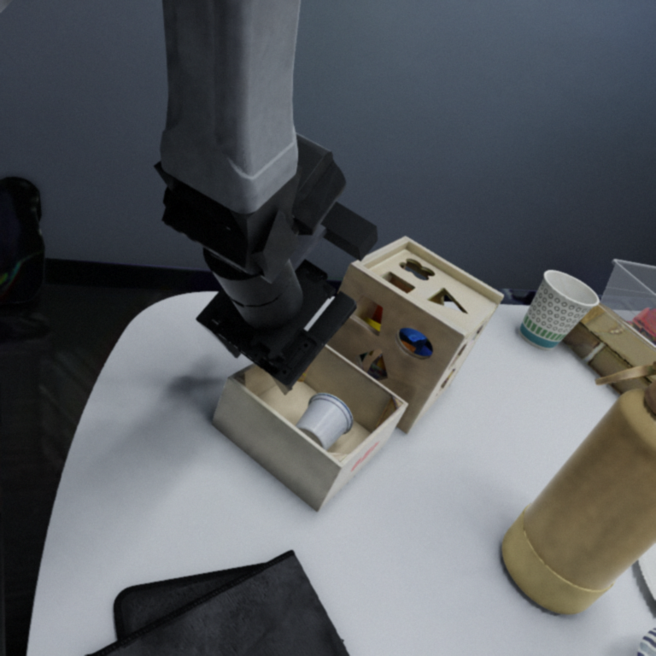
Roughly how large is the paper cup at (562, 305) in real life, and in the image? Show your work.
Actual span ~ 12.2 cm
Opposite edges: (543, 350), (575, 278)
Apparent span = sqrt((575 - 543)**2 + (350 - 278)**2) = 79 px
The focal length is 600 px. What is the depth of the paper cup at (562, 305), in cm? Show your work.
Depth = focal length * actual span / apparent span = 600 * 12.2 / 79 = 92.7 cm
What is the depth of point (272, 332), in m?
0.518
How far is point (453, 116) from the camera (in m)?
2.019
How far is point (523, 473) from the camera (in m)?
0.677
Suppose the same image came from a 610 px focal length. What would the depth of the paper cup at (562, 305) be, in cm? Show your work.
Depth = focal length * actual span / apparent span = 610 * 12.2 / 79 = 94.2 cm
